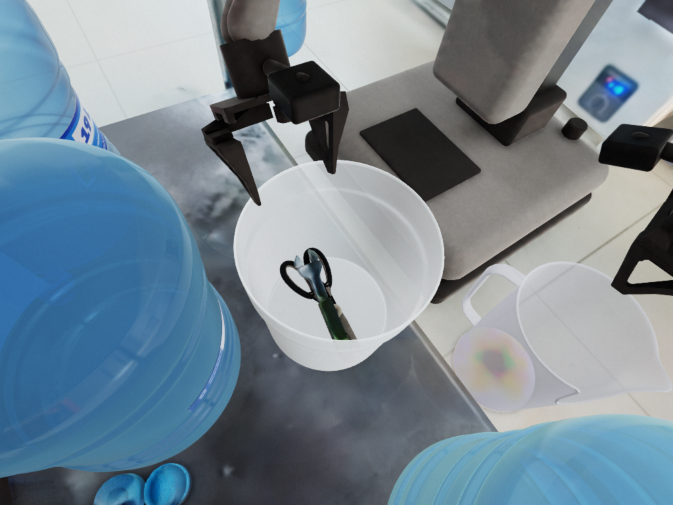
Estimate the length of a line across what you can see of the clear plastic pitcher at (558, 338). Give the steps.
Actual size ≈ 22.6 cm
Endpoints: (550, 262), (566, 404)
Apparent size = √((566 - 550)² + (404 - 262)²) = 143 px
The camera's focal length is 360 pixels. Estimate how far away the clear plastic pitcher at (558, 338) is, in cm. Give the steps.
Distance = focal length · actual size / apparent size = 360 · 22.6 / 143 = 56.9 cm
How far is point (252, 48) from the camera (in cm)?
30.6
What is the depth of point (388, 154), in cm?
69.0
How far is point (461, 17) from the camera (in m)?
0.56
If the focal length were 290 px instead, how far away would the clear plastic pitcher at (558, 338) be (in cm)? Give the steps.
Distance = focal length · actual size / apparent size = 290 · 22.6 / 143 = 45.8 cm
